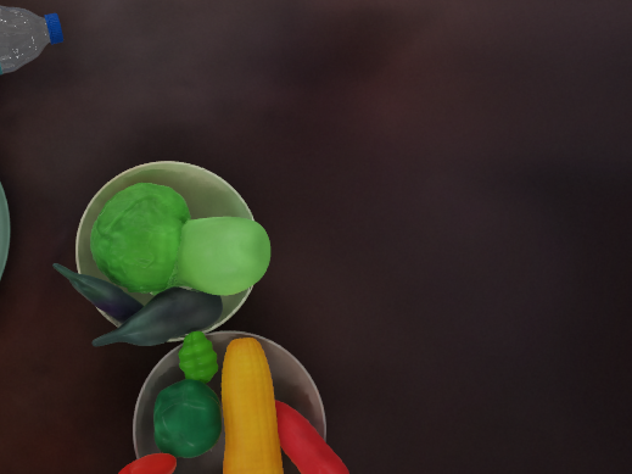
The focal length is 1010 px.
(1) Between the yellow toy food at (246, 362) and the light green toy vegetable at (238, 244), what's the distance (cm)? Reply in plain English.
Solution: The Euclidean distance from the yellow toy food at (246, 362) to the light green toy vegetable at (238, 244) measures 10.6 cm.
(2) How much is the width of the light green toy vegetable at (238, 244) (cm)? Reply in plain English.
Solution: Side to side, the width of the light green toy vegetable at (238, 244) is about 8.3 cm.
(3) the toy cabbage at (130, 243) how wide
(in cm) Reply in plain English.
Solution: The width of the toy cabbage at (130, 243) is 7.8 cm.
(4) Not the length, the width: how wide is the green toy pepper at (190, 400) (cm)? Reply in plain English.
Solution: The real-world width of the green toy pepper at (190, 400) is close to 5.9 cm.
(5) What's the distance between the toy eggplant at (177, 305) and the green toy pepper at (190, 400) (cm)? Reply in plain English.
Solution: Going straight from the toy eggplant at (177, 305) to the green toy pepper at (190, 400) covers 8.3 cm.
